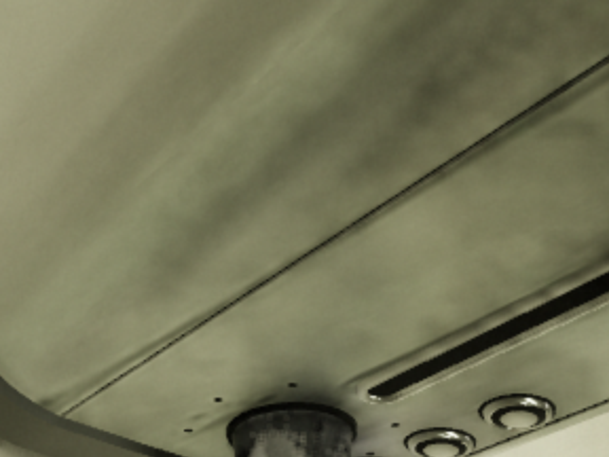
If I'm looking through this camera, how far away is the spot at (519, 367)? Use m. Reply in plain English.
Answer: The spot at (519, 367) appears at a camera distance of 0.16m.
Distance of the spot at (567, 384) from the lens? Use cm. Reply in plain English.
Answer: From the viewpoint of this photo, the spot at (567, 384) is 17cm away.
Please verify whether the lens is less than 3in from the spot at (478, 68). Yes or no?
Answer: No.
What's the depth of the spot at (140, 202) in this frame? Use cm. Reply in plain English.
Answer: From the viewpoint of this photo, the spot at (140, 202) is 14cm away.
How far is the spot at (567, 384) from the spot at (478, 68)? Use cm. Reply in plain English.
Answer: Straight-line distance, the spot at (567, 384) to the spot at (478, 68): 8cm.
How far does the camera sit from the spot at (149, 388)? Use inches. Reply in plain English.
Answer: Relative to the camera, the spot at (149, 388) sits at a depth of 7in.
